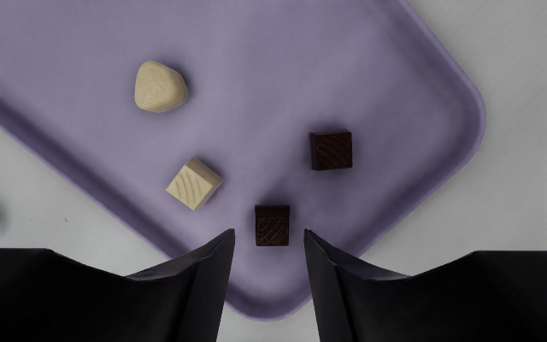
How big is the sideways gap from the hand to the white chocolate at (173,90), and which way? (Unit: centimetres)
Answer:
left: 5.7
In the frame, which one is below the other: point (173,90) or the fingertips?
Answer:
the fingertips
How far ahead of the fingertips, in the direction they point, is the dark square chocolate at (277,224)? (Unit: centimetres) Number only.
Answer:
0.5
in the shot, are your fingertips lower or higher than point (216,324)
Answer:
higher
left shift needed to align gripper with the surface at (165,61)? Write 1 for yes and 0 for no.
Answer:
1
